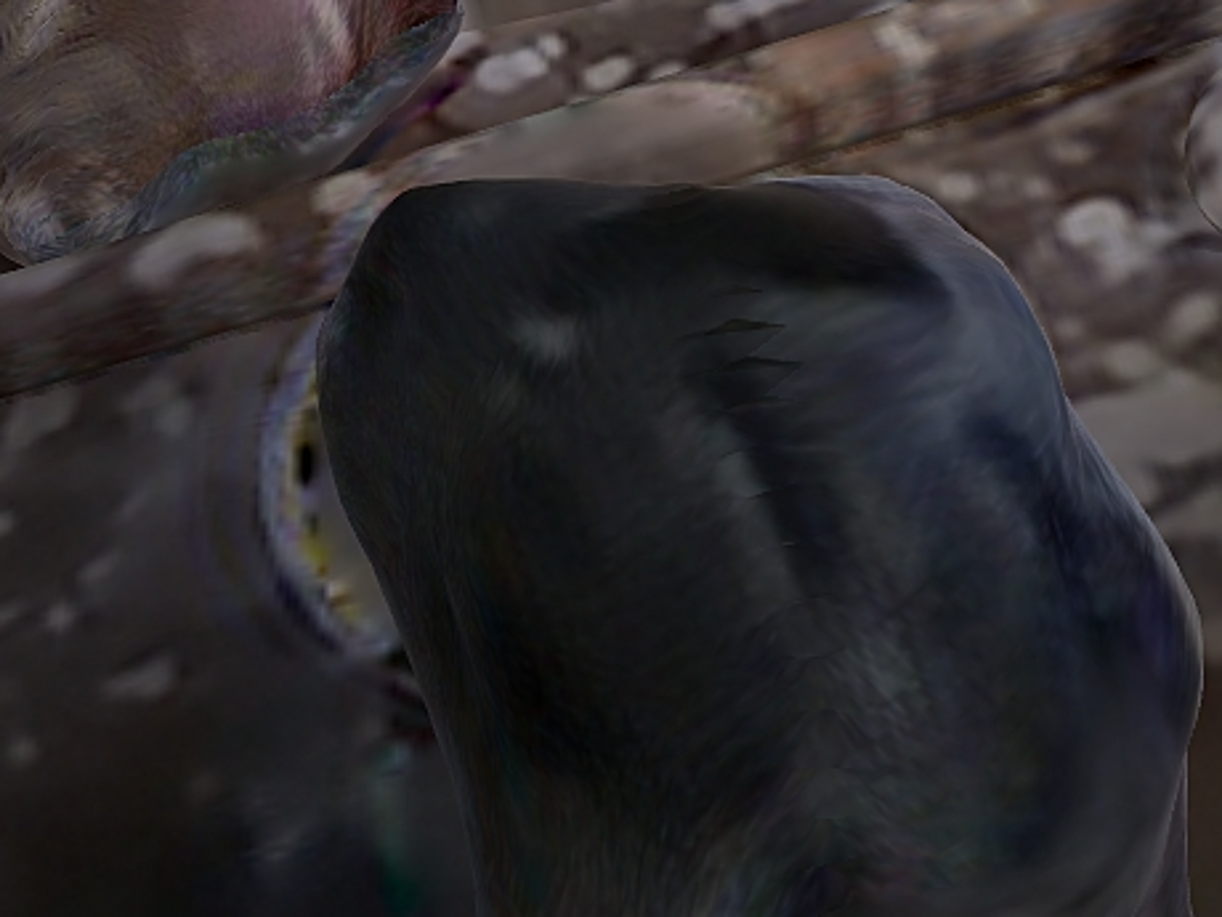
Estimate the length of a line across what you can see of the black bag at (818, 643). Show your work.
Actual span: about 12.2 cm
Endpoints: (403, 643), (1203, 643)
Span in pixels = 1203 - 403 = 800 px
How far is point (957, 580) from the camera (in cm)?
27.7
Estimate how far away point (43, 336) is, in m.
0.619
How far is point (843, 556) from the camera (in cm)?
27.6
